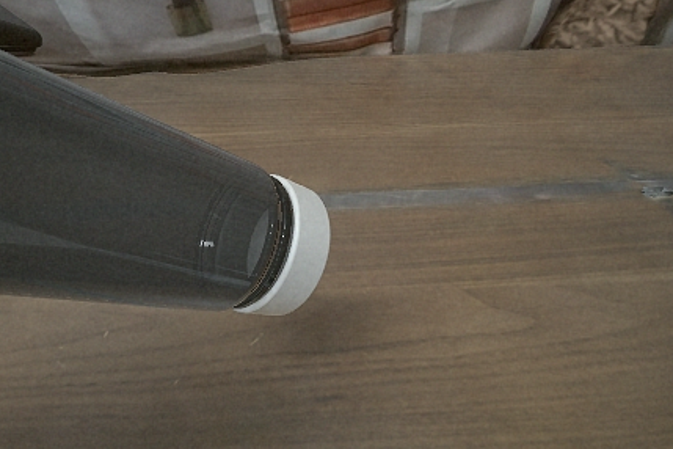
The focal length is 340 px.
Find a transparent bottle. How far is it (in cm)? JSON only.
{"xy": [2, 226], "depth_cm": 4.2}
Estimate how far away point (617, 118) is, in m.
0.323
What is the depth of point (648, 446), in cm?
14.7
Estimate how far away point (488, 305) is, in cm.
19.3
